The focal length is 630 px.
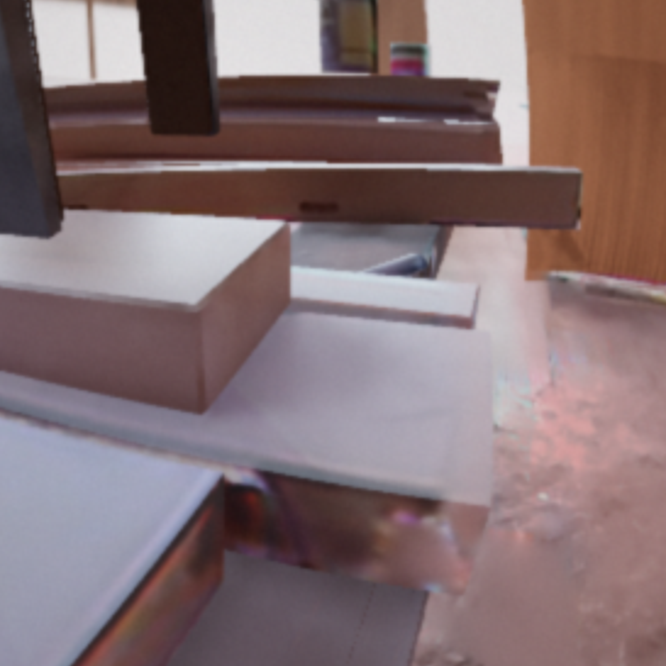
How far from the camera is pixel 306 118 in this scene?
2.941ft

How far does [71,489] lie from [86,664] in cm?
3.8

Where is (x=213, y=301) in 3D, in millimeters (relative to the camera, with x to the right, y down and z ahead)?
(-26, -7, 132)

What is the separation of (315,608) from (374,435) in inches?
1.50

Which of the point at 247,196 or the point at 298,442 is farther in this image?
the point at 247,196

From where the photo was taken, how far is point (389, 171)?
0.709 meters

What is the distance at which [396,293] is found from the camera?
221 millimetres

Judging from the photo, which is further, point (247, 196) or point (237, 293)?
point (247, 196)

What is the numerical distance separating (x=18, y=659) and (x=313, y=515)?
6.6 centimetres

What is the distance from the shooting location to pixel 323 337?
17.5 centimetres

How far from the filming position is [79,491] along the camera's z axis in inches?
4.04

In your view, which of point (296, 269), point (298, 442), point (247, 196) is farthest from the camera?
point (247, 196)

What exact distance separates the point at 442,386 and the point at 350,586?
0.173ft

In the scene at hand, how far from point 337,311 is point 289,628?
118mm

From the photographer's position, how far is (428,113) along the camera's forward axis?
32.86 inches

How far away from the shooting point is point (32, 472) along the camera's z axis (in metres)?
0.106

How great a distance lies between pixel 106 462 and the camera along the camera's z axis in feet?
0.366

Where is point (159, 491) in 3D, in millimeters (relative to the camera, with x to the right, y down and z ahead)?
(-29, 28, 105)

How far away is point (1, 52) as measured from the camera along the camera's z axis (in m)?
0.089

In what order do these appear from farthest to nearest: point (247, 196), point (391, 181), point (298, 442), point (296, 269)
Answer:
point (247, 196) > point (391, 181) > point (296, 269) > point (298, 442)

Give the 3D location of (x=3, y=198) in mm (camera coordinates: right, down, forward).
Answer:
(-64, -26, 108)

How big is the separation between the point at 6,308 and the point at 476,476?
0.115m

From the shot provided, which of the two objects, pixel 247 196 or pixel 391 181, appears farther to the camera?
pixel 247 196
